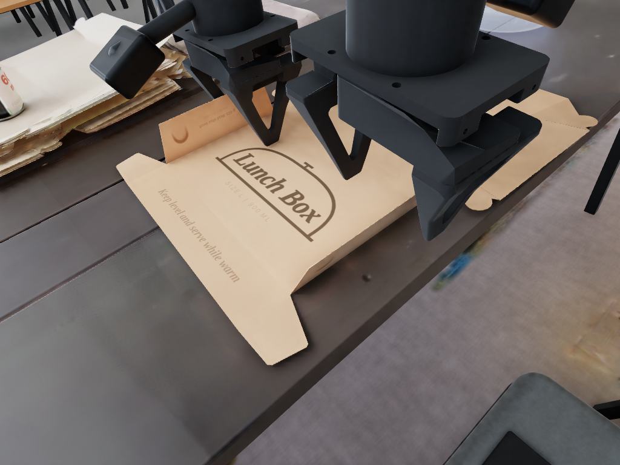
Operator: From the camera's point of view, which is nearer: the surface at (97, 213) or the surface at (72, 382)? Answer in a sentence.
Robot: Comparing how far the surface at (97, 213) and the surface at (72, 382) are from the camera, the nearer is the surface at (72, 382).
Operator: Does the camera see the surface at (254, 334) at a greater distance than the surface at (427, 310)?
Robot: no
Operator: Please determine how far apart the surface at (295, 314) and the surface at (97, 213) are. [centimetres] Answer in a sentence.
Robot: Between the surface at (295, 314) and the surface at (97, 213), the distance is 20.4 centimeters.
